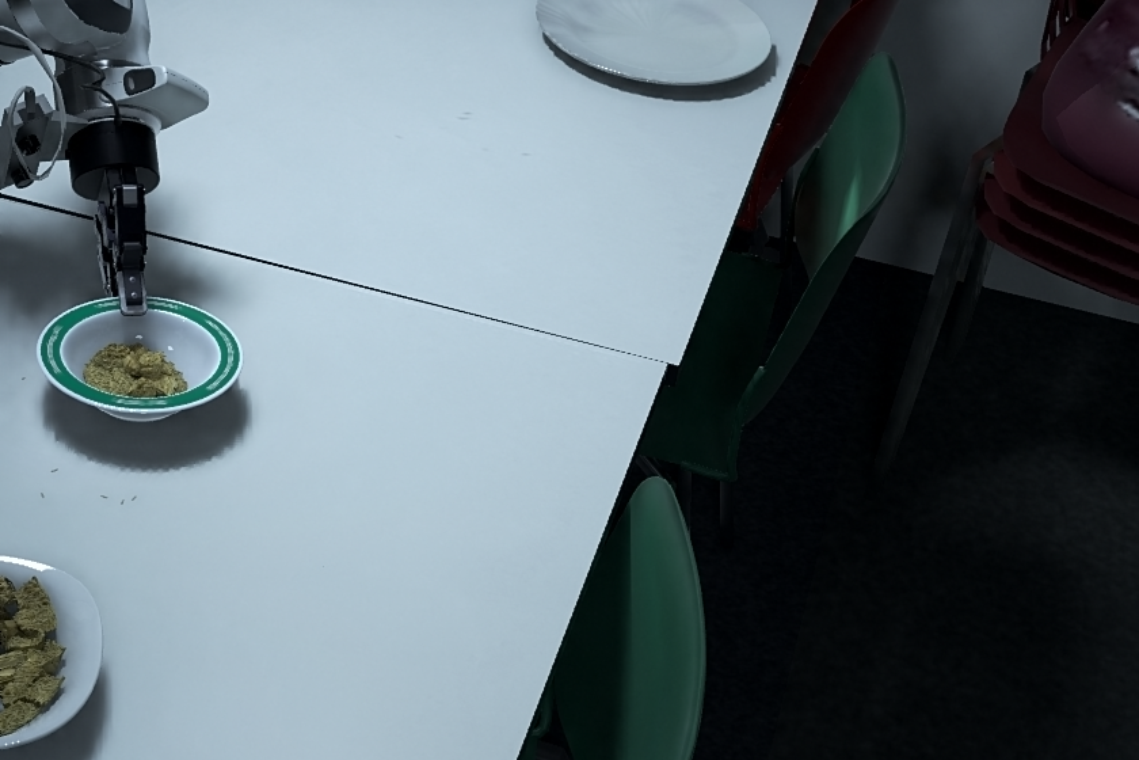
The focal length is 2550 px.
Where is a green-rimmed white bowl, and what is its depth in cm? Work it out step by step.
Position in the image: (190, 346)
Opposite edges: (36, 359), (243, 359)
Span in pixels = 243 - 36 = 207 px
Physical span ~ 16.7 cm
Distance from the camera = focal length * physical span / span in pixels = 2550 * 16.7 / 207 = 205.7 cm
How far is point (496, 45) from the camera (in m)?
2.761
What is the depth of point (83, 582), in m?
1.936
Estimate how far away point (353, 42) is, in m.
2.711
